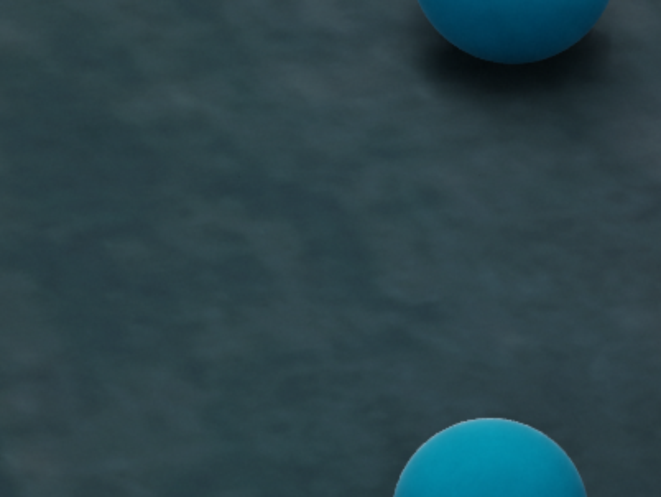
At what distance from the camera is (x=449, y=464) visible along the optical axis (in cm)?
116.4

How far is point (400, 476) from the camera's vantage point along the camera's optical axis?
118.2 centimetres

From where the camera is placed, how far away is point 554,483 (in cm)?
116.5

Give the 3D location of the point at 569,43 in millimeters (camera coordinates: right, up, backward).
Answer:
(71, 61, -1381)

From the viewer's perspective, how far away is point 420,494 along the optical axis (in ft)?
3.826

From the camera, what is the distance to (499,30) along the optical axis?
1.367 m

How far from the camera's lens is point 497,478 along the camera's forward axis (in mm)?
1160

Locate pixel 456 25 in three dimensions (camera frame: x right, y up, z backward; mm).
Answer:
(37, 66, -1372)

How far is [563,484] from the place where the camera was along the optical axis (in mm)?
1167

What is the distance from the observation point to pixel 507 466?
3.811ft

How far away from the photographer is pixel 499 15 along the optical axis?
1.363 meters
